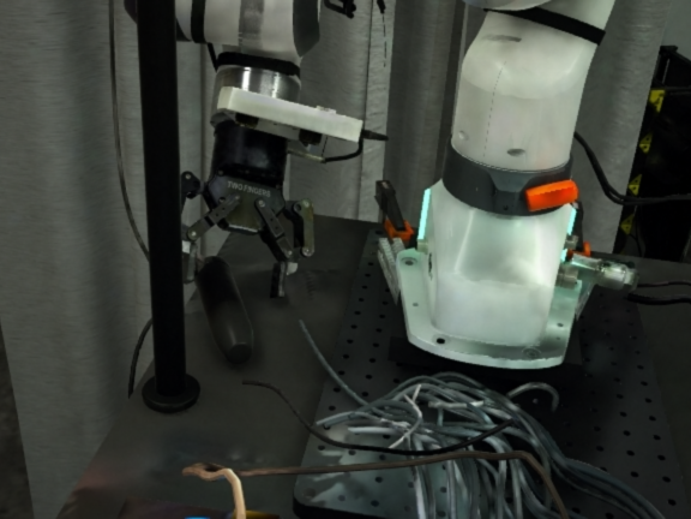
Q: Give me the depth of the dark gray cylinder at (235, 351).
A: I'd estimate 78.7 cm.
Q: camera to point (452, 433) longer than camera to point (226, 209)?
A: No
Q: Is point (30, 117) farther from the camera than point (527, 430), or is it the other way around?
A: Point (30, 117), it's more distant.
